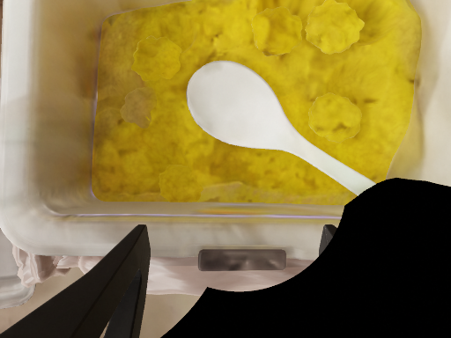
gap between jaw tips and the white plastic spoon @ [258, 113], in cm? 21.5 cm
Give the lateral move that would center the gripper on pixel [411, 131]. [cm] right 14.9 cm
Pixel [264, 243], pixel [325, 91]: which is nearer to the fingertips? pixel [264, 243]
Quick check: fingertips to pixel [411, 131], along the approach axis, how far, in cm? 17.7 cm
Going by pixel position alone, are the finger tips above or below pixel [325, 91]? below
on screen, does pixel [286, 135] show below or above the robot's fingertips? above
